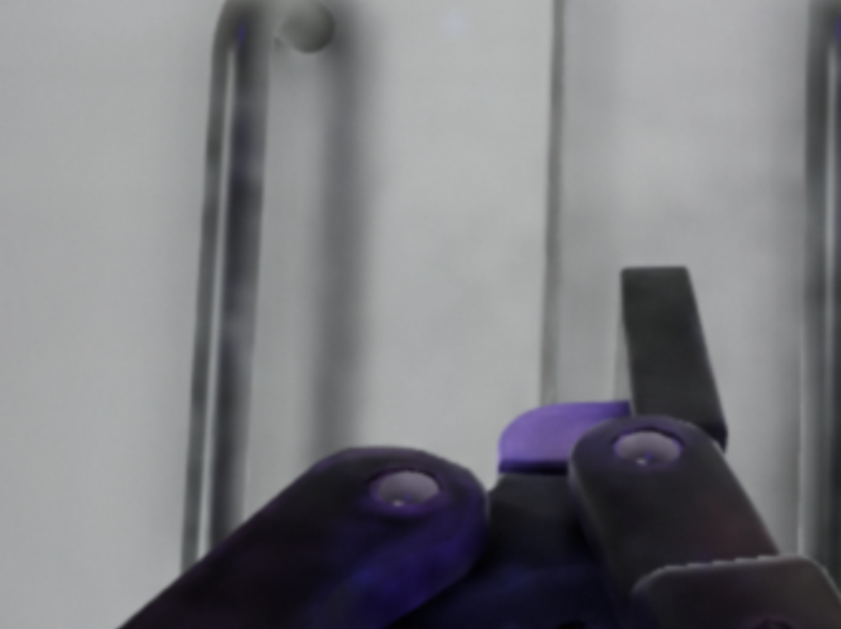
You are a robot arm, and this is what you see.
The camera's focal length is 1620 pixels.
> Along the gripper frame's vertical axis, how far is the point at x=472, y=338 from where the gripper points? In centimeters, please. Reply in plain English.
It's 2.5 cm down in the gripper's frame.
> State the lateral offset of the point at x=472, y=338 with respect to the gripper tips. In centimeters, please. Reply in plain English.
Close to 3.9 cm left.
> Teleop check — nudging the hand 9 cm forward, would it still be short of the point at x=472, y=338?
No.
